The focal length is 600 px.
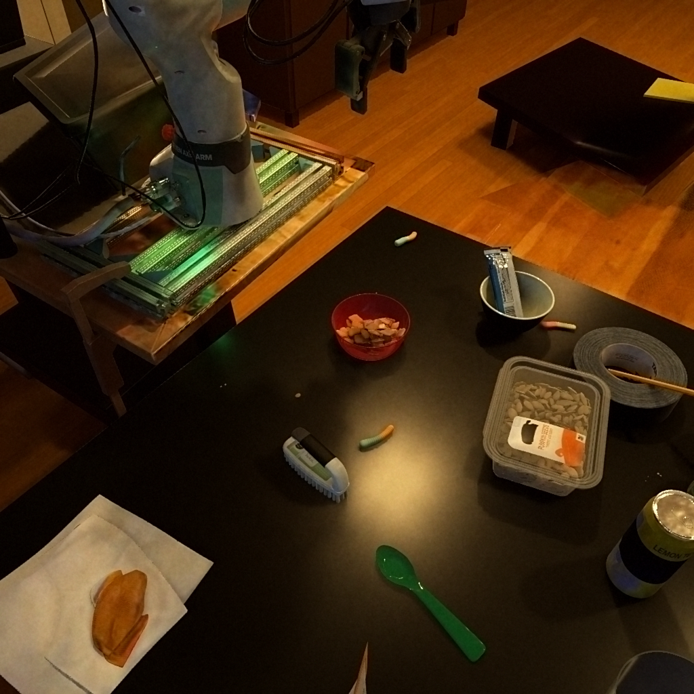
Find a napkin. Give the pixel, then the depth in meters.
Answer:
(52,582), 0.687 meters

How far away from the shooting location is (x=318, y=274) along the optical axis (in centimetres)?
107.1

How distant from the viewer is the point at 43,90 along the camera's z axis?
1.079 meters

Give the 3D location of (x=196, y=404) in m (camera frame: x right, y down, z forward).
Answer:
(-0.217, 0.082, 0.868)

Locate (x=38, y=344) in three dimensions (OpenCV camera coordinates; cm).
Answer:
(-83.9, -0.6, 164.5)

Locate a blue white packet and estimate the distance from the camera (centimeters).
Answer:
[497, 274], 96.0 centimeters

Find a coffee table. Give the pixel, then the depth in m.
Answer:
[630,143], 2.381 m

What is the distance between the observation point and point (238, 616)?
2.181 feet

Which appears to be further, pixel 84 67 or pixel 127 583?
pixel 84 67

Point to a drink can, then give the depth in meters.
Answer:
(652, 556), 0.615 meters

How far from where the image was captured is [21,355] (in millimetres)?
1618

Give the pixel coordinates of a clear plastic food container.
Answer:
(573, 419)

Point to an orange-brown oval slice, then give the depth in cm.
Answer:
[114,591], 67.1 cm

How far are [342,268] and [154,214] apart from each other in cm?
33.0

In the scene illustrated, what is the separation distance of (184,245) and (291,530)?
519mm

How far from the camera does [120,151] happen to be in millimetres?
1106

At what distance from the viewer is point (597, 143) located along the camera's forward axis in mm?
2378

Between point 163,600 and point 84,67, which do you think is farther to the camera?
point 84,67

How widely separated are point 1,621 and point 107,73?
934mm

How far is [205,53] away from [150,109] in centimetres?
35.3

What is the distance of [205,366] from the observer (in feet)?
3.009

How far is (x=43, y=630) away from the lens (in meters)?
0.650

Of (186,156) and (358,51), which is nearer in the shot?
(358,51)
